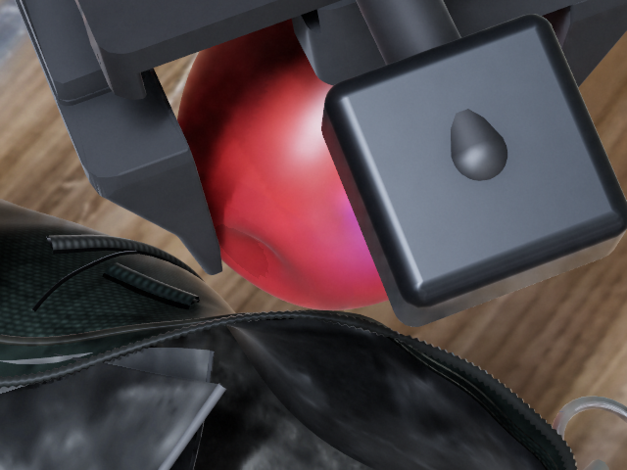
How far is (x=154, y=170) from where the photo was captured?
0.492m

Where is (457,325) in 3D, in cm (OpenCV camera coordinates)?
(4.3, 2.7, 76.4)

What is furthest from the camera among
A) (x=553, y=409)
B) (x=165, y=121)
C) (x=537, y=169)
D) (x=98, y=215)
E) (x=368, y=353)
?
(x=98, y=215)

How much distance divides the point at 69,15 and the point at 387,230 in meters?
0.112

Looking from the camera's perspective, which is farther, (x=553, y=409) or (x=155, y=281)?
(x=553, y=409)

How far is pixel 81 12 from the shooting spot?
0.481 m

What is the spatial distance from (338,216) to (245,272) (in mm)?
38

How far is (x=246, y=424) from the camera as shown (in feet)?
2.213

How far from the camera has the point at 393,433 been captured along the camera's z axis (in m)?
0.640

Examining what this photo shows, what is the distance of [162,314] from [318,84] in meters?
0.134

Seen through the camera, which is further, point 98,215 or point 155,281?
point 98,215

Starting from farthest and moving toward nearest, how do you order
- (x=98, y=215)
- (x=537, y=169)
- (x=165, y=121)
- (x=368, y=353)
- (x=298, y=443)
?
(x=98, y=215), (x=298, y=443), (x=368, y=353), (x=165, y=121), (x=537, y=169)

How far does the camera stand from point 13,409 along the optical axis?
63.4 cm

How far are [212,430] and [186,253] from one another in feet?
0.422

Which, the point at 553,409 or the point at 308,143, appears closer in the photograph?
the point at 308,143

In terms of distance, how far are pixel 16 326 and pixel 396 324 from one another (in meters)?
0.162

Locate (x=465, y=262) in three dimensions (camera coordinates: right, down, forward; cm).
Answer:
(2.5, 0.5, 42.5)

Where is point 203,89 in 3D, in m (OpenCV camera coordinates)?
(-0.023, -0.031, 0.536)

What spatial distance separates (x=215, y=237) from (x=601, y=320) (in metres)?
0.244

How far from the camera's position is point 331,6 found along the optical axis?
47.8cm

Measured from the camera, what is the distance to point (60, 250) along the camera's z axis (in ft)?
2.149

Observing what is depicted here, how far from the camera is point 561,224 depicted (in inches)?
16.80

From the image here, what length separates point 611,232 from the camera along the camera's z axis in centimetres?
42.9
